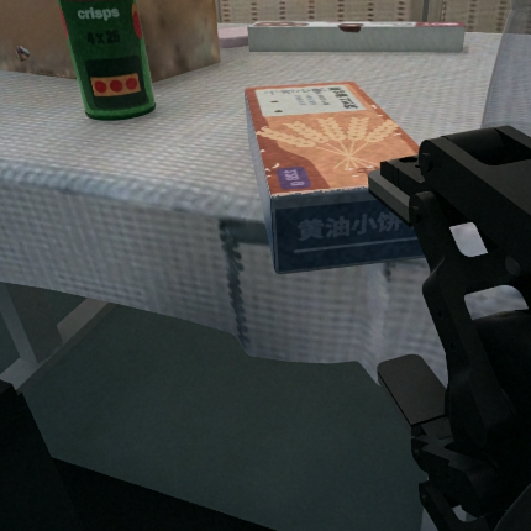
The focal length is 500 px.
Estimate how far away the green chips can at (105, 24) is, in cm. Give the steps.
Actual span ≈ 6.5 cm
Opposite edges: (65, 33), (139, 18)
Span in the image = √((139 − 65)² + (33 − 18)²) = 76 px
Distance from the camera = focal length × actual span ÷ span in the image = 500 × 6.5 ÷ 76 = 42.8 cm
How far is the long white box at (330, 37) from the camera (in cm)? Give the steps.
Actual span ≈ 31.7 cm
Opposite edges: (248, 37), (464, 37)
Span in the image = 464 − 248 = 216 px
Distance from the camera = focal length × actual span ÷ span in the image = 500 × 31.7 ÷ 216 = 73.4 cm
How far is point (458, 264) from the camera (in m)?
0.13
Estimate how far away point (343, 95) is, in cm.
37.6
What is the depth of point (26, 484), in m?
0.21
